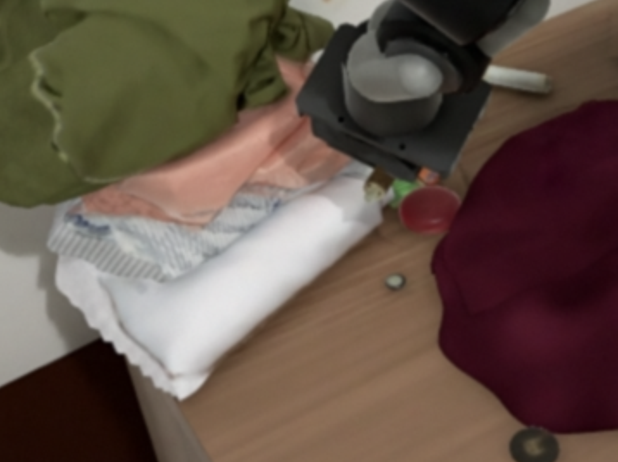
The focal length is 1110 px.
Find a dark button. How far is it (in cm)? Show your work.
Position in the image: (525, 442)
Edge pixels: (509, 448), (558, 448)
Size in the image = 558 - 509 = 49 px
Physical size ≈ 2.9 cm
Distance = focal length * physical size / size in the image = 1110 * 2.9 / 49 = 65.7 cm
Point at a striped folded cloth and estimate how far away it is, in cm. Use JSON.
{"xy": [175, 249], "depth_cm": 73.7}
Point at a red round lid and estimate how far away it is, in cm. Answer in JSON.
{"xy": [425, 211], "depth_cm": 82.7}
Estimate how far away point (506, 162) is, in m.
0.813
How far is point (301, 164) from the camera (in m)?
0.764
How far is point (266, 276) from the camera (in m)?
0.758
